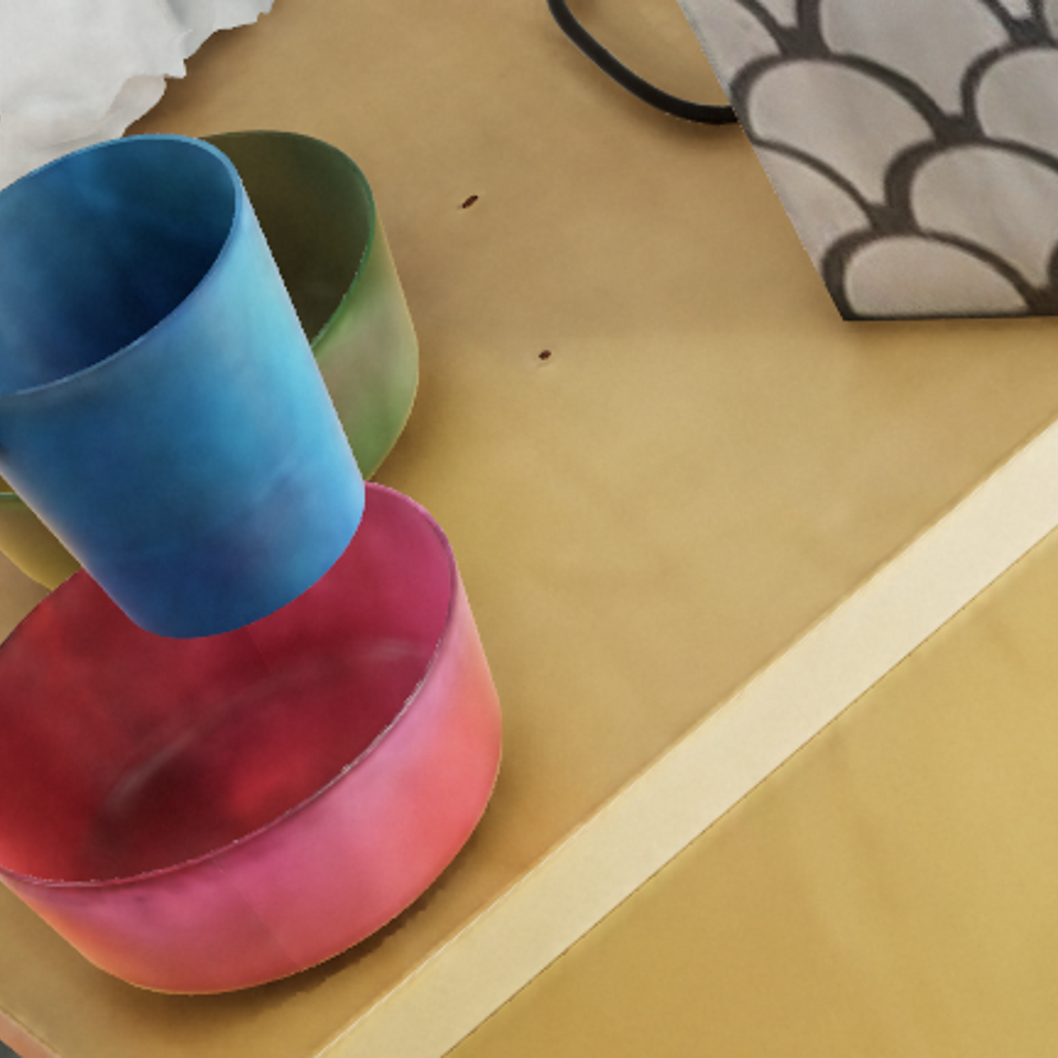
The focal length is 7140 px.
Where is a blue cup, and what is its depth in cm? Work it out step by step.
Position in the image: (180, 522)
Endpoints: (44, 166), (236, 629)
Size in pixels = sqrt((236 - 44)^2 + (629 - 166)^2) = 501 px
Actual size: about 10.4 cm
Distance from the camera = focal length * actual size / size in pixels = 7140 * 10.4 / 501 = 148.2 cm
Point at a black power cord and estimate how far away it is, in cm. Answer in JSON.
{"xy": [571, 33], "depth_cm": 168.6}
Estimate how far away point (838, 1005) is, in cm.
152.1
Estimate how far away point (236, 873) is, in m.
1.44
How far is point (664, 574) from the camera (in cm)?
152.4
